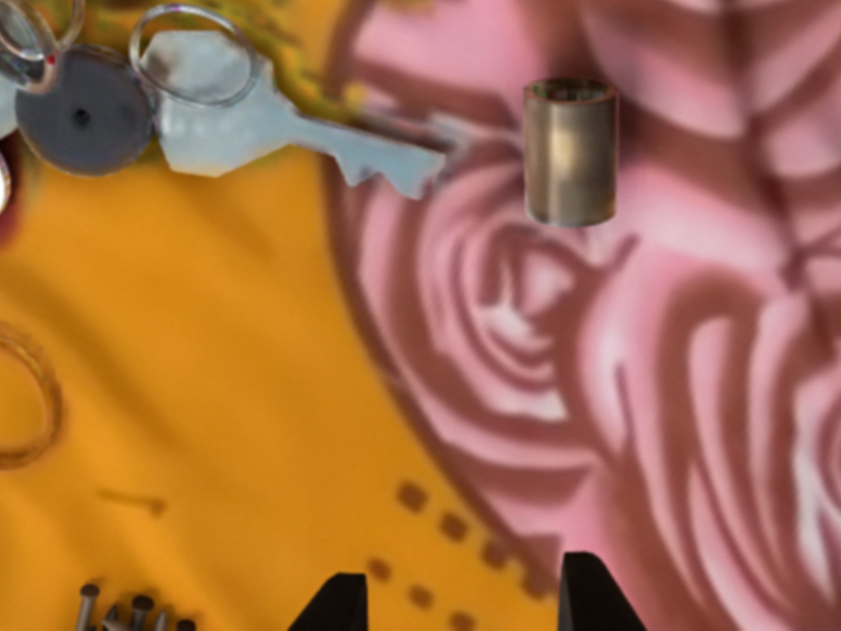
Would you say the metal bushing is left or right of the gripper?
right
Find the distance between the metal bushing and the camera. [millimeters] Digits only.
187
How far away is the dark grey disc from the hand's fingertips, in millimeters? Digits only.
114
How far must the arm move sideways so the gripper is aligned with point <551, 173>, in millimeters? Digits only. Positive means right.
10
In this picture, how far from the camera is point <551, 173>, in millimeters? Digits only.
189
